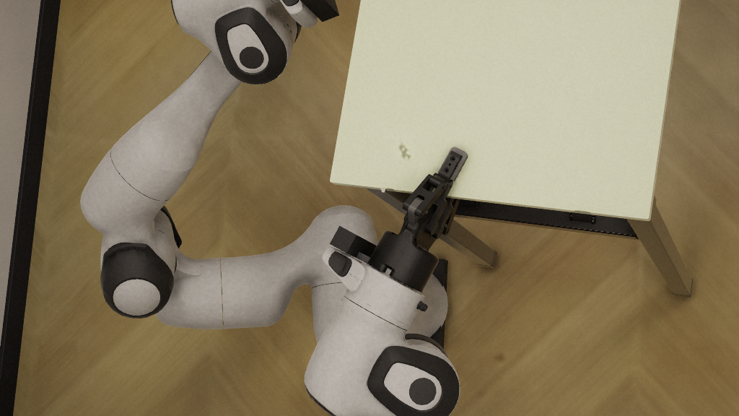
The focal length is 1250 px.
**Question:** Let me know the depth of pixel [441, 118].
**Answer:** Looks like 1.53 m.

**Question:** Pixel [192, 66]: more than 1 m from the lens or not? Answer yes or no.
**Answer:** Yes.

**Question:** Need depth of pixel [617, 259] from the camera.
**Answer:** 2.18 m from the camera.

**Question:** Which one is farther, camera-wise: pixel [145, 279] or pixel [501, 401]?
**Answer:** pixel [501, 401]

